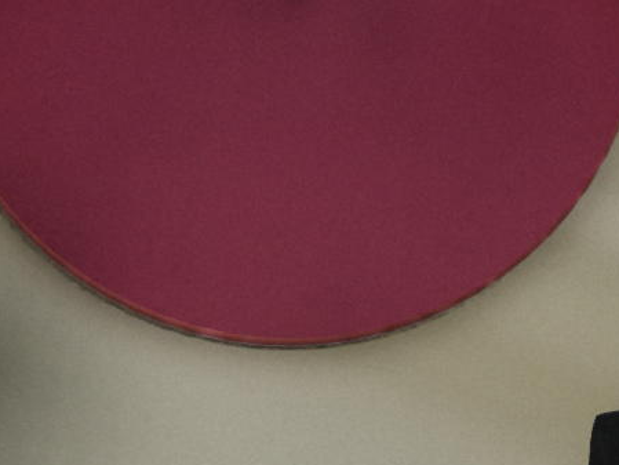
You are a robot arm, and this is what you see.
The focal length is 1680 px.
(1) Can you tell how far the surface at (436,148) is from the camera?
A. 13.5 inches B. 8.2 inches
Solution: B
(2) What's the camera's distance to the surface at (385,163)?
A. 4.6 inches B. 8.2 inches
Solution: B
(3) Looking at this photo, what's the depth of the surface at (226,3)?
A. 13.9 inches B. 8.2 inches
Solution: B
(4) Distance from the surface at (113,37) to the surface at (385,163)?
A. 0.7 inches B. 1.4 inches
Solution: B
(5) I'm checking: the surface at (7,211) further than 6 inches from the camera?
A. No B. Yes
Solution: B
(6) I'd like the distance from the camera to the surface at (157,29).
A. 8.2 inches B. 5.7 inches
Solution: A
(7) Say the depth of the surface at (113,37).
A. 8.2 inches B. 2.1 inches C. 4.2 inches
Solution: A
